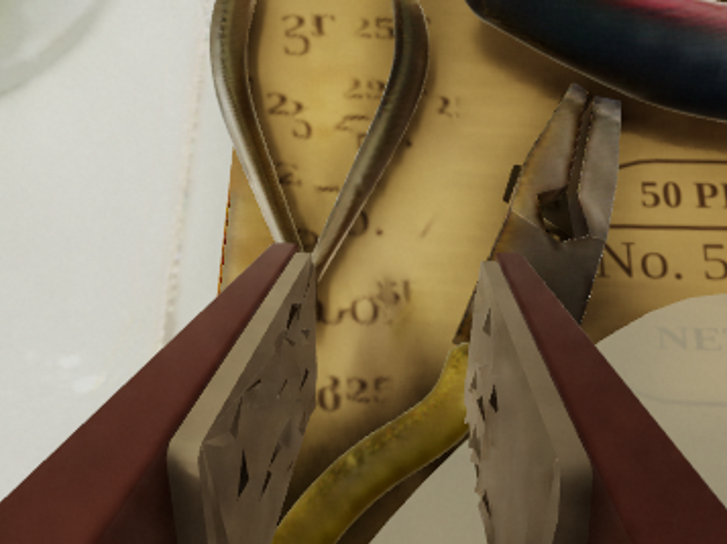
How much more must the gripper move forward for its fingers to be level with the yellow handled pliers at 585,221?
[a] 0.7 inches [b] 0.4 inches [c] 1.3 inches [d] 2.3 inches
c
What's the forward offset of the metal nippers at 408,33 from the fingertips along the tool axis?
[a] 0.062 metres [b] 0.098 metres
a
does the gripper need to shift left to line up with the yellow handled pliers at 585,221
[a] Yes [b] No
b
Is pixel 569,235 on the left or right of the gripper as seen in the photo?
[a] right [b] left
a
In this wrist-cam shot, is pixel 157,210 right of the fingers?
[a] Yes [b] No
b
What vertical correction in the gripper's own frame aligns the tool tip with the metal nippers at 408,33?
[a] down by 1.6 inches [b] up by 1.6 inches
b
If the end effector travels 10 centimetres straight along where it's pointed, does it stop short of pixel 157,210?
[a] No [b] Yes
a
